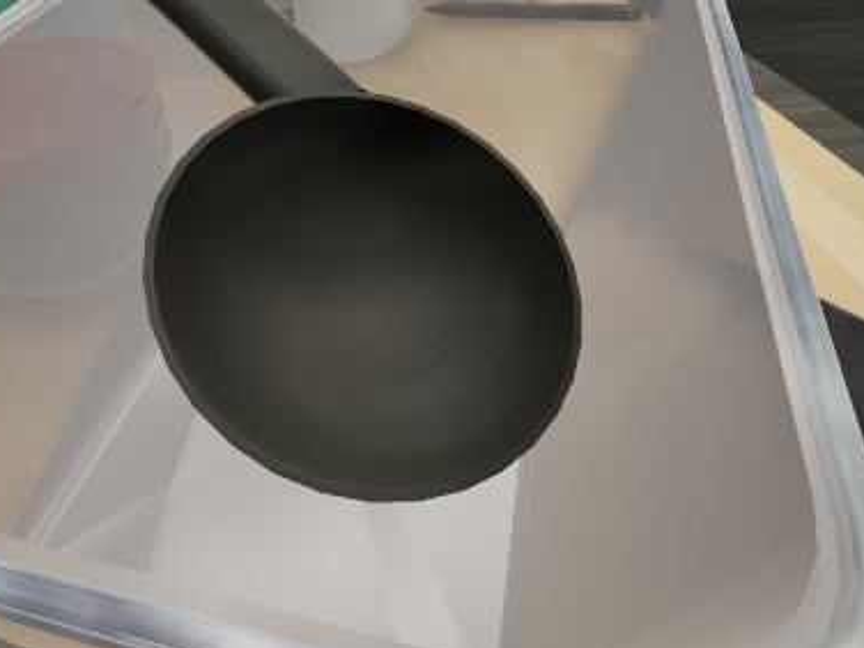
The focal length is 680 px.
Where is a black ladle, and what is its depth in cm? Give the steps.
Pixel: (288, 286)
Edge pixels: (144, 250), (569, 253)
Span in the image = sqrt((569 - 144)^2 + (253 - 250)^2) = 425 px
True span: about 9.5 cm
Distance from the camera = focal length * true span / span in the image = 680 * 9.5 / 425 = 15.2 cm
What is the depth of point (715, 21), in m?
0.157
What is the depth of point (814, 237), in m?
0.270
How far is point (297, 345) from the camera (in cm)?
16.1
